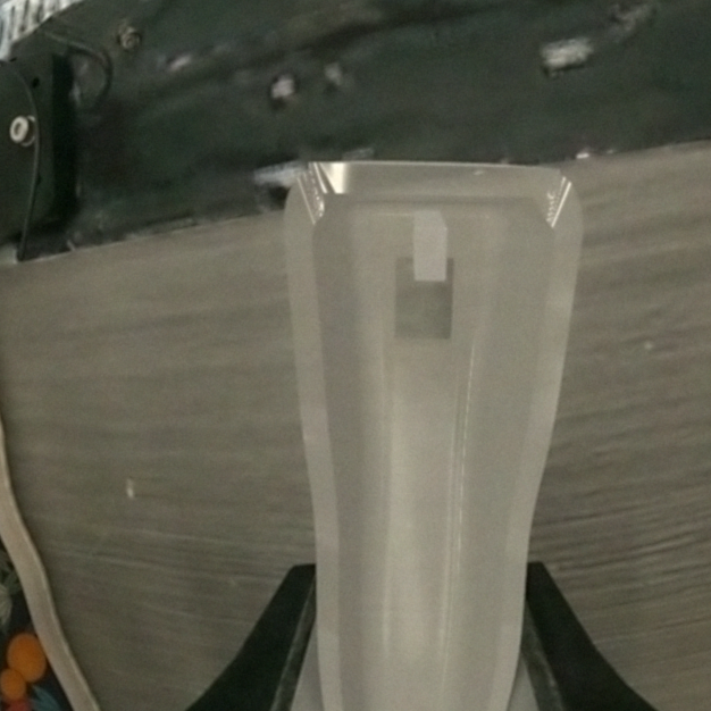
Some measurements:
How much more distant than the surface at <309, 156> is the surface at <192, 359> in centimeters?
2.9

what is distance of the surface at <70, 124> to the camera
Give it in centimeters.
19.1

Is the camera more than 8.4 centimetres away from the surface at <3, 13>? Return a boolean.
true

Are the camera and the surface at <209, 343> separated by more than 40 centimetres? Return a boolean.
false

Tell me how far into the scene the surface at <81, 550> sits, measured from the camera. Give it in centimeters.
23.2

